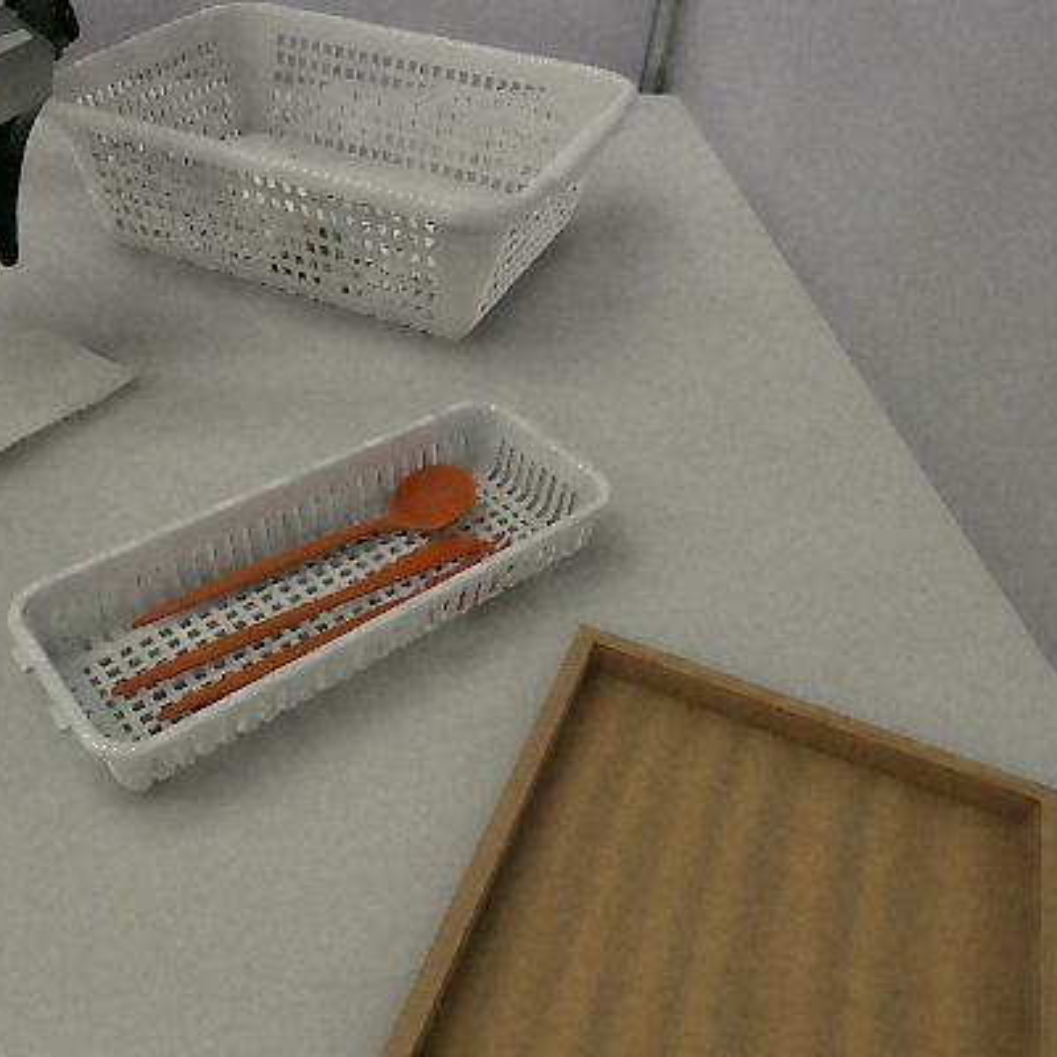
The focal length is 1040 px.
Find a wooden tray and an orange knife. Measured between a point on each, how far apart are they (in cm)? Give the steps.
Wooden tray: pixel (432, 994), depth ≈ 32.6 cm
Orange knife: pixel (429, 553), depth ≈ 50.3 cm
Gap across the image ≈ 13.4 cm
Depth gap = 50.3 − 32.6 = 17.7 cm
Distance = √(gap across the image² + depth gap²) = √(13.4² + 17.7²) = 22.2 cm
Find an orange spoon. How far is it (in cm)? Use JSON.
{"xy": [429, 498], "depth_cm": 53.2}
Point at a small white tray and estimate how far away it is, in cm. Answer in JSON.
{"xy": [72, 585], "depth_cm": 44.0}
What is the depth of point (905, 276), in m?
0.60
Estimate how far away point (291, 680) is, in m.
0.40
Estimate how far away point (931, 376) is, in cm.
57.4
